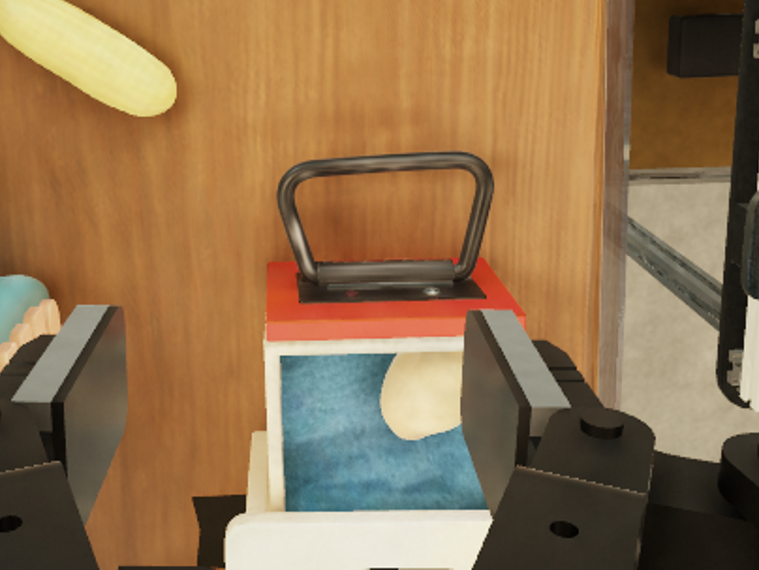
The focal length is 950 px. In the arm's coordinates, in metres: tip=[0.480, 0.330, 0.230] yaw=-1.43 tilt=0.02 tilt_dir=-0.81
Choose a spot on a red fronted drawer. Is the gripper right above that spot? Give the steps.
Red fronted drawer: at (446, 286)
Where the gripper would land: (290, 101)
Gap right in the picture: about 0.073 m
Gap up in the picture: about -0.078 m
Picture right, in the arm's axes = (cos(yaw), sin(yaw)) = (cos(-1.43), sin(-1.43)) = (0.140, -0.990)
Picture up, in the arm's axes = (-sin(yaw), cos(yaw)) = (0.990, 0.140)
Move = gap right * picture right + gap up * picture up = 0.073 * (0.140, -0.990) + (-0.078) * (0.990, 0.140) = (-0.067, -0.083) m
Goal = tip + move = (0.480, 0.330) + (-0.067, -0.083) = (0.413, 0.247) m
Distance to move = sqrt((-0.067)^2 + (-0.083)^2) = 0.107 m
Lined up (within 0.02 m)? 0.107 >= 0.02, so no
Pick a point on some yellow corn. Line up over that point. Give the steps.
Yellow corn: at (100, 63)
Where the gripper would land: (290, 101)
Gap right in the picture: about -0.085 m
Gap up in the picture: about 0.021 m
Picture right, in the arm's axes = (cos(yaw), sin(yaw)) = (cos(-1.43), sin(-1.43)) = (0.140, -0.990)
Picture up, in the arm's axes = (-sin(yaw), cos(yaw)) = (0.990, 0.140)
Move = gap right * picture right + gap up * picture up = -0.085 * (0.140, -0.990) + 0.021 * (0.990, 0.140) = (0.009, 0.087) m
Goal = tip + move = (0.480, 0.330) + (0.009, 0.087) = (0.489, 0.417) m
Distance to move = sqrt(0.009^2 + 0.087^2) = 0.087 m
Lined up to begin with (within 0.02 m)? 0.087 >= 0.02, so no
